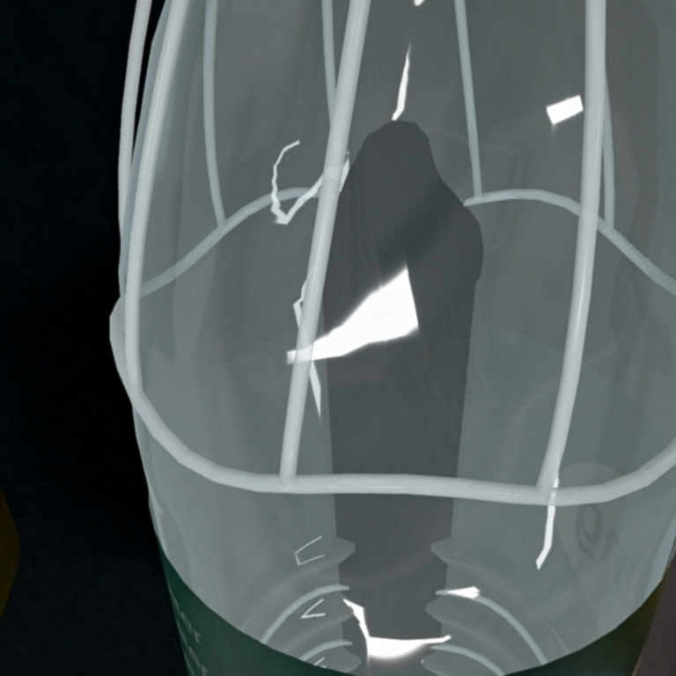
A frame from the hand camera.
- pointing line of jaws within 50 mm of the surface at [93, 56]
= no
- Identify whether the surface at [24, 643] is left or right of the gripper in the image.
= left
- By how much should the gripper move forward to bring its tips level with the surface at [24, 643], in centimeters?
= 2.7
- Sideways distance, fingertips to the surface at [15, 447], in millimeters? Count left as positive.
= +59
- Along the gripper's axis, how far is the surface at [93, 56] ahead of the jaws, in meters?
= 0.027
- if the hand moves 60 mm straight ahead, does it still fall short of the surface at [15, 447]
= no
